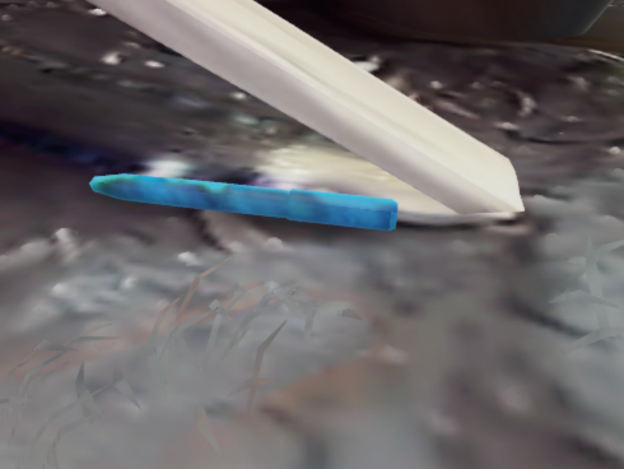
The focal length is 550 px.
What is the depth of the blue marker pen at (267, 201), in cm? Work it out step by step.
Real size ≈ 12.2 cm
Opposite edges: (89, 183), (397, 215)
Size in the image = sqrt((397 - 89)^2 + (215 - 183)^2) = 310 px
Depth = focal length * real size / size in the image = 550 * 12.2 / 310 = 21.6 cm
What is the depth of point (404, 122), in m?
0.23
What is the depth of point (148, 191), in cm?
21.6
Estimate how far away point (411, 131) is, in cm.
22.0
